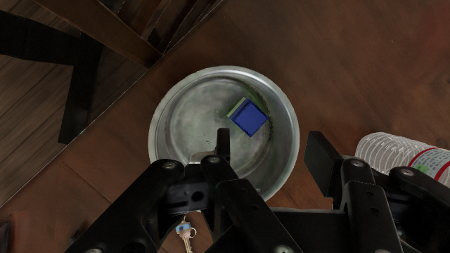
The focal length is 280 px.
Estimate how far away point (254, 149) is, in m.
0.369
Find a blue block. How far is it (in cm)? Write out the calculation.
Pixel: (249, 122)
Edges: (238, 107), (260, 127)
Span in pixels = sqrt((260 - 238)^2 + (127 - 107)^2) = 30 px
Real span ≈ 3.4 cm
Depth = focal length * real span / span in pixels = 280 * 3.4 / 30 = 31.7 cm
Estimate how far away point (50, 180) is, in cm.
34.5
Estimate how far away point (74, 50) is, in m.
0.810
